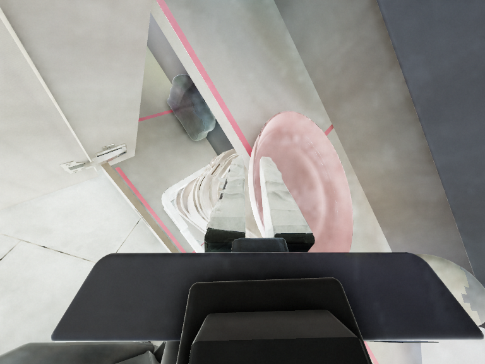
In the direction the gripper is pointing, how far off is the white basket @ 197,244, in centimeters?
3.6 centimeters.
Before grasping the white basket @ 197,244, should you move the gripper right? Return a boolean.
False
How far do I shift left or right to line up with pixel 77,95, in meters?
Left: 0.202 meters.
